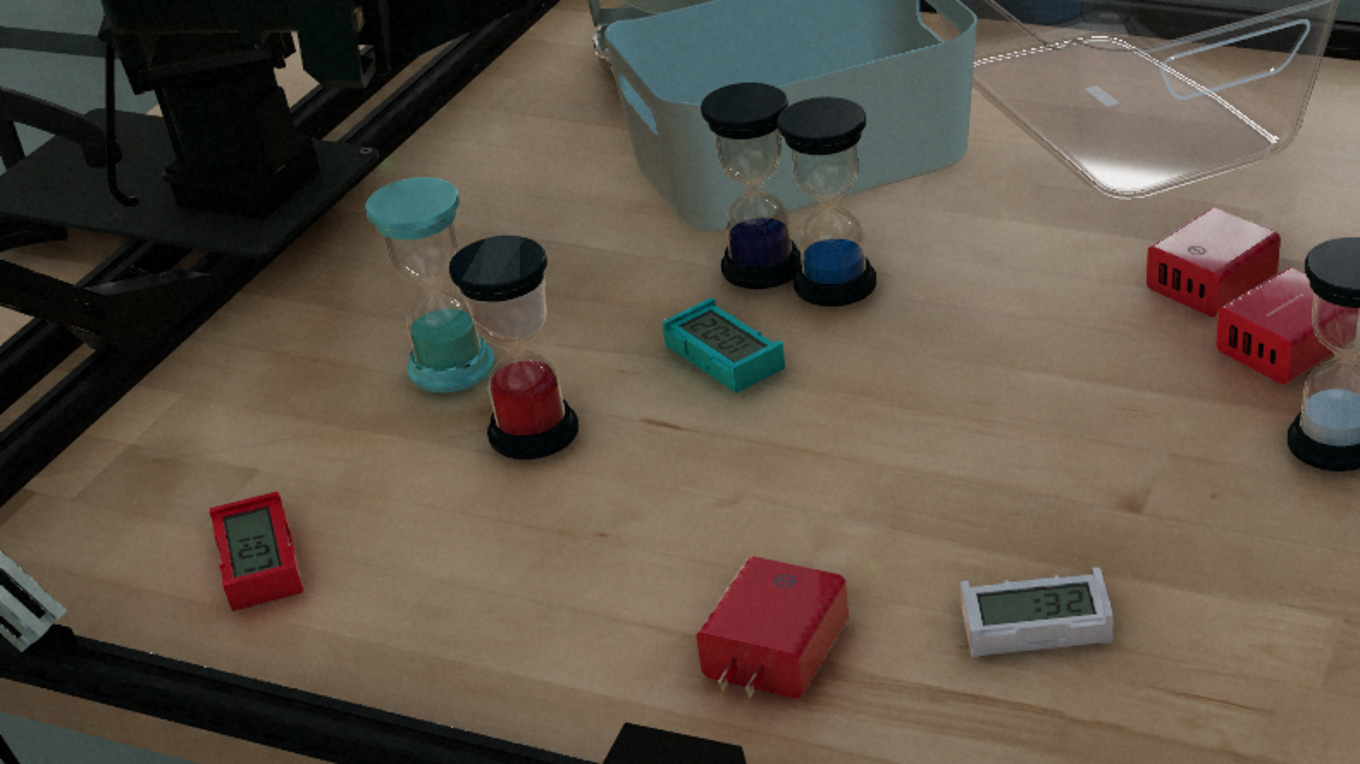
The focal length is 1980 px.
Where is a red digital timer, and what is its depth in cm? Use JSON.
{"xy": [259, 536], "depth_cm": 93.3}
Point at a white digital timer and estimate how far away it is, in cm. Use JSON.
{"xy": [992, 613], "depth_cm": 86.3}
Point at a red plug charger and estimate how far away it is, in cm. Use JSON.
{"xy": [778, 608], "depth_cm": 85.2}
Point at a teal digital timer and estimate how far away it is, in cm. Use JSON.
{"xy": [694, 329], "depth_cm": 104.4}
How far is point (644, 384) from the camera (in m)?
1.03
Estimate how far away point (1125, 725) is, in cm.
82.7
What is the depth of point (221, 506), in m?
0.95
